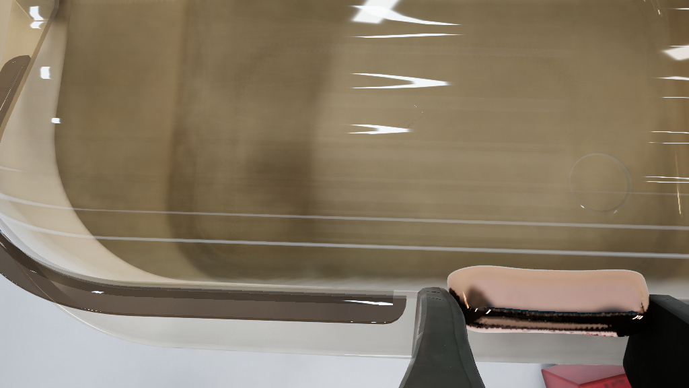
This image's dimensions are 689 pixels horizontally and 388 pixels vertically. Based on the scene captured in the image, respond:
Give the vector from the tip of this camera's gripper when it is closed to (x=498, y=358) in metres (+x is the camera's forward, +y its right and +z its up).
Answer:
(0.043, 0.004, -0.022)

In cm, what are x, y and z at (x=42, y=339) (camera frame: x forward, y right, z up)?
(29.8, -17.9, -8.6)

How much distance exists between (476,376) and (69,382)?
293 mm

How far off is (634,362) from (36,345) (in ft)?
1.025

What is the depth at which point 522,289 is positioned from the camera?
0.108 metres

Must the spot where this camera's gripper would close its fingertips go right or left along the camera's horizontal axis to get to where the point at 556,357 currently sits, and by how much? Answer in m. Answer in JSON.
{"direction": "right", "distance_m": 0.023}

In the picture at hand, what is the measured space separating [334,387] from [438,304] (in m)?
0.208

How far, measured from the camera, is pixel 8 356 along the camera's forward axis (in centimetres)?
29.6

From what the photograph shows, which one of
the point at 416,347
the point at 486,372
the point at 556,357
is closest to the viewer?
the point at 416,347

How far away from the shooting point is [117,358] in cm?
29.5

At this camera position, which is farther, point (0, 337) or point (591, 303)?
point (0, 337)

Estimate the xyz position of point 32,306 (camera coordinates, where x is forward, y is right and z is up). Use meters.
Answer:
(0.301, -0.187, -0.068)

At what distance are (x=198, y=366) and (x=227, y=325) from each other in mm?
148

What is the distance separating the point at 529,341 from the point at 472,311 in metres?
0.070

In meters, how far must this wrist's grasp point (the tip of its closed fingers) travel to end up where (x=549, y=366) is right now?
0.201

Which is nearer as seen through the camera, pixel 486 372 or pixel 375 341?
pixel 375 341

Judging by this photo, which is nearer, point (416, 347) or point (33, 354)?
point (416, 347)

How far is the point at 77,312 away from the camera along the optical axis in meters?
0.166

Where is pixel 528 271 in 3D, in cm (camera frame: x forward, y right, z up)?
(11.1, 4.1, -1.7)

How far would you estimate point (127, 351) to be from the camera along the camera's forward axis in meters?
0.296

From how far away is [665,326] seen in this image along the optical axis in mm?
105

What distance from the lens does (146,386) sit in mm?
292

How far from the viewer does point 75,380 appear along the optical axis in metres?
0.293

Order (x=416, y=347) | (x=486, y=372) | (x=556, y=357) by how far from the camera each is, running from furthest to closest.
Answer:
(x=486, y=372) → (x=556, y=357) → (x=416, y=347)

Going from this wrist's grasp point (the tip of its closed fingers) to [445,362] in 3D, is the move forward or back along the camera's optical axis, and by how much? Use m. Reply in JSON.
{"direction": "back", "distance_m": 0.036}

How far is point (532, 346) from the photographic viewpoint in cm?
16.3

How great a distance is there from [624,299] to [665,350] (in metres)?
0.013
